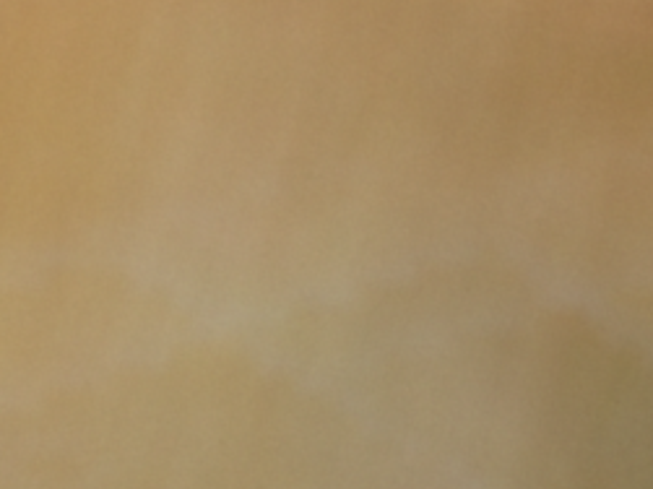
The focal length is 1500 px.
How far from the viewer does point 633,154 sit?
278mm

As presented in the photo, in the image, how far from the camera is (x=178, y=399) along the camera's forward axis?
0.30 metres

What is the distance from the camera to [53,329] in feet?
1.03

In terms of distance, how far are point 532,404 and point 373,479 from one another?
0.03m

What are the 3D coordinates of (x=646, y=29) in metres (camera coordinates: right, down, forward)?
(0.058, -0.039, 0.277)

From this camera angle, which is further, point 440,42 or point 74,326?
point 74,326

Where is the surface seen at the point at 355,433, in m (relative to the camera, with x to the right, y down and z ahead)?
(0.005, 0.037, 0.293)

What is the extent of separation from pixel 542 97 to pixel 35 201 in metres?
0.11

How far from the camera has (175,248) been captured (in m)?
0.31

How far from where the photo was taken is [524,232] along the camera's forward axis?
0.28 m

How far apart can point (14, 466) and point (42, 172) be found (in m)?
0.06

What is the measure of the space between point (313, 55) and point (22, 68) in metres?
0.07

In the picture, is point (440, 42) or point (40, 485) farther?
point (40, 485)

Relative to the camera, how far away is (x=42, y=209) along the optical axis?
12.47 inches

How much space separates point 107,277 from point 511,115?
0.09 meters

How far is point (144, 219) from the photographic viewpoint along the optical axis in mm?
309

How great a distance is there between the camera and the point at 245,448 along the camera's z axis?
0.30 metres

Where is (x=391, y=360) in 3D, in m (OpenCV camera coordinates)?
(0.012, 0.022, 0.291)

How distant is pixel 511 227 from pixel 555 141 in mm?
18

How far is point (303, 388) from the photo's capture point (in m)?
0.30
